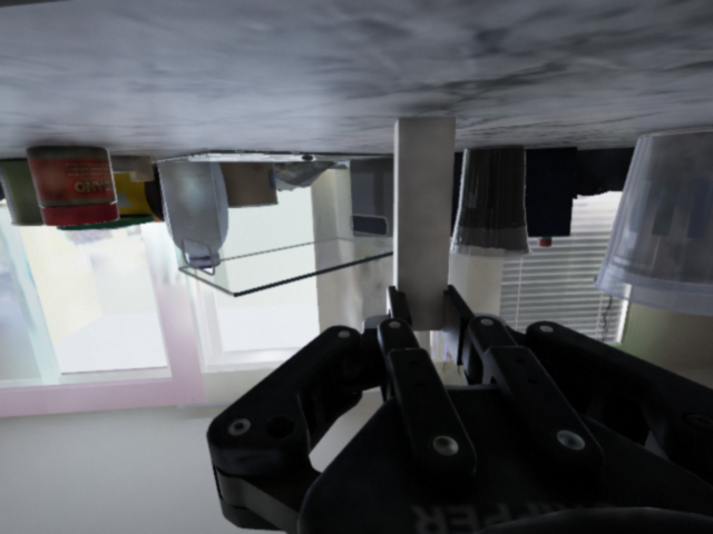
Work out how far the off-white rectangular block seen at (431, 226) is from the camera's viewpoint.
[A] 15 centimeters [B] 8 centimeters
=> [A]
Between the clear plastic bin seen at (236, 213) and the plastic cup seen at (480, 204), which is further from where the shot was taken?
[A] the clear plastic bin [B] the plastic cup
=> [B]
What's the range from the camera to the spot at (338, 124)?
[A] 18 centimeters [B] 32 centimeters [C] 11 centimeters [D] 6 centimeters
=> [A]
How far from the camera would you say the red lidded jar seen at (54, 164) is?
[A] 45 centimeters [B] 23 centimeters [C] 11 centimeters [D] 92 centimeters
=> [B]
6.8 centimeters — is the spot at (119, 81) closer than that to the camera?
[A] No [B] Yes
=> [A]
What distance is the spot at (694, 476) from the camera at?
[A] 7 centimeters [B] 4 centimeters
=> [A]
